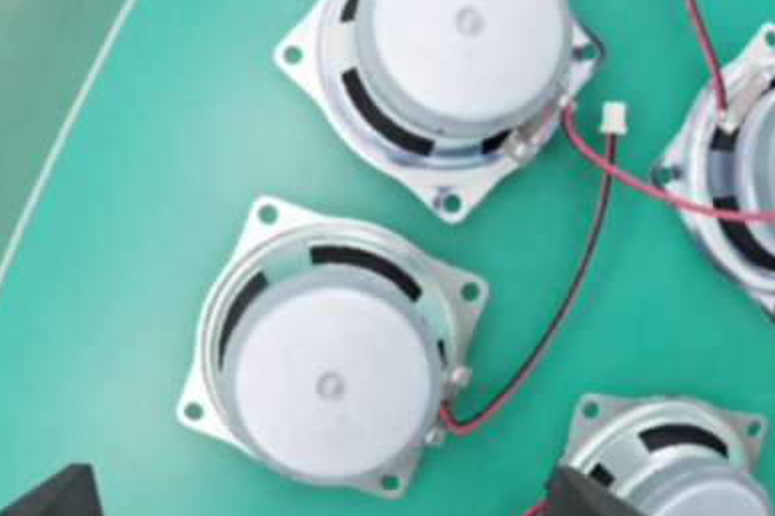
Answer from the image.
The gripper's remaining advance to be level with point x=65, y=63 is four inches.
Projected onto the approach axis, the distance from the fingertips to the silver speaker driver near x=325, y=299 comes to two inches.
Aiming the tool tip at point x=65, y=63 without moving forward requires three inches left and two inches up.
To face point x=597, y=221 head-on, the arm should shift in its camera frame up.
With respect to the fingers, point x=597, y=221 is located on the right.
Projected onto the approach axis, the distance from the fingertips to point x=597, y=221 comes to three inches.
